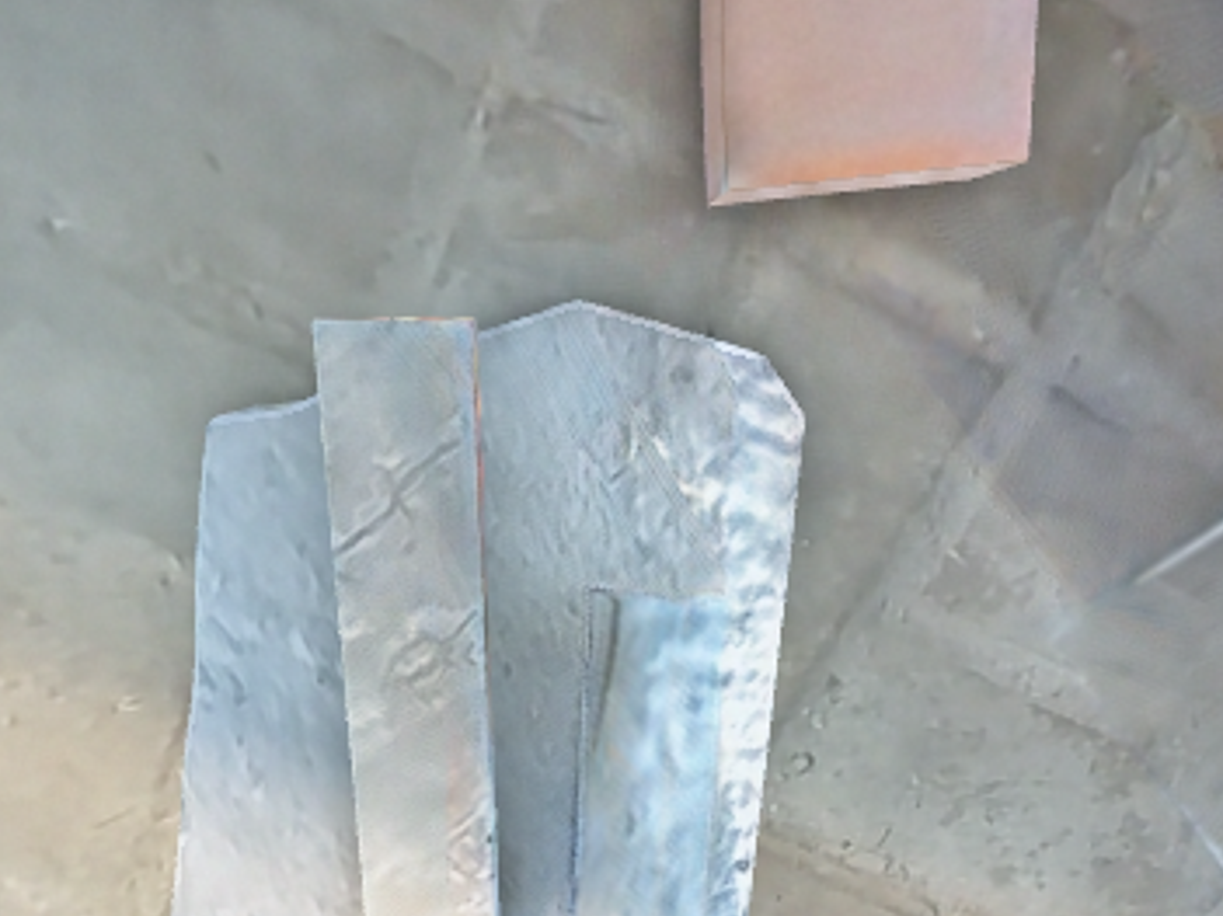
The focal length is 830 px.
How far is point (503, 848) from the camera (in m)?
0.28
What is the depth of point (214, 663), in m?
0.28
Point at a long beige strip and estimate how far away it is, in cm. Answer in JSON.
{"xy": [433, 506], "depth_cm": 21.8}
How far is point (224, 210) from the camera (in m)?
0.28
